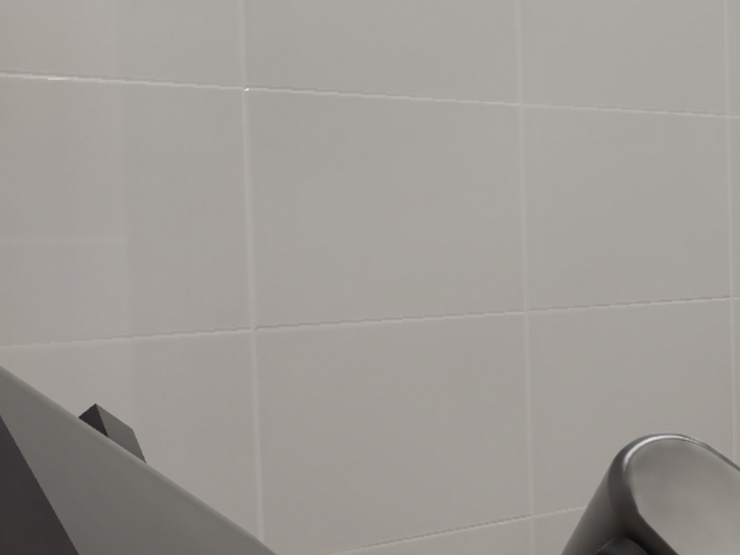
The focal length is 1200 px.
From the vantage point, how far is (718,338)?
4.402 feet

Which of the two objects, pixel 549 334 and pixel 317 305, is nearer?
pixel 317 305

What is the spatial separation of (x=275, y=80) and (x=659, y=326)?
20.43 inches

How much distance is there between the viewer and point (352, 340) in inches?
42.00

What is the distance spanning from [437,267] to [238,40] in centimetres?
28.0

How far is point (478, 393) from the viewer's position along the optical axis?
3.765 ft

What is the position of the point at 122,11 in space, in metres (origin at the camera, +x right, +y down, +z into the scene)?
(-0.194, -0.209, 0.948)

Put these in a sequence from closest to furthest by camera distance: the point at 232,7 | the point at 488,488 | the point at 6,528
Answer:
1. the point at 6,528
2. the point at 232,7
3. the point at 488,488

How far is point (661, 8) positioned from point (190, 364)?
65.8 cm

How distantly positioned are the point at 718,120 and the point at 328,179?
0.518 meters

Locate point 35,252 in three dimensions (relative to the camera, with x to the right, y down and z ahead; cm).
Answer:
(-25.4, -1.9, 90.5)

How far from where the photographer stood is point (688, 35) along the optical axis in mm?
1316

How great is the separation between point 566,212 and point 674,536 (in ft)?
3.680

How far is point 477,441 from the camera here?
3.760 ft

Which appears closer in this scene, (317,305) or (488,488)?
(317,305)

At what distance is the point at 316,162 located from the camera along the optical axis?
1047mm

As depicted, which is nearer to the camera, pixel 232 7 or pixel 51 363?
pixel 51 363

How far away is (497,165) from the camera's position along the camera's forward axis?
116.3 cm

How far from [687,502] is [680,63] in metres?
1.261

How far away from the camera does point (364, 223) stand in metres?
1.075

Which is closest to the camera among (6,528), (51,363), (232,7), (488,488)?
(6,528)

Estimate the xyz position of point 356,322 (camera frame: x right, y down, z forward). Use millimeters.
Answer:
(-12, 40, 1070)

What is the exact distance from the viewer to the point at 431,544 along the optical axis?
111.5cm
